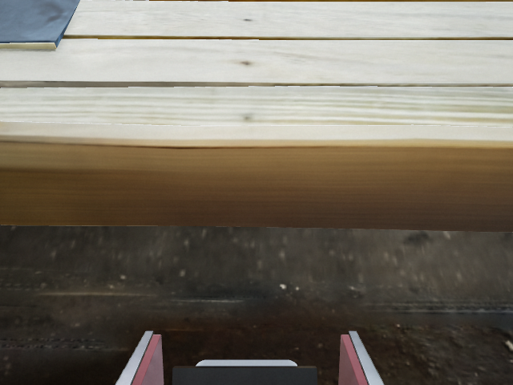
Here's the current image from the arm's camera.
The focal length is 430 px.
(1) How far across, left or right, is the spot at pixel x=289, y=199 from the jaws?
Solution: Right: 3.1 cm
(2) What's the straight-line gap from fingertip to the spot at pixel x=462, y=224?
Solution: Approximately 29.8 cm
(3) Before grasping the spot at pixel x=218, y=90, what lateral and vertical alignment move is needed?
Solution: Left: 3.1 cm / up: 10.8 cm
